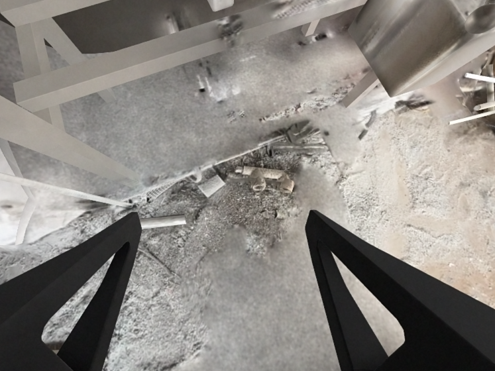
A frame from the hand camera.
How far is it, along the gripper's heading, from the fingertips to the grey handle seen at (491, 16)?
Approx. 15.1 centimeters.

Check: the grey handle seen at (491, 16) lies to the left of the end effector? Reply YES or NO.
NO

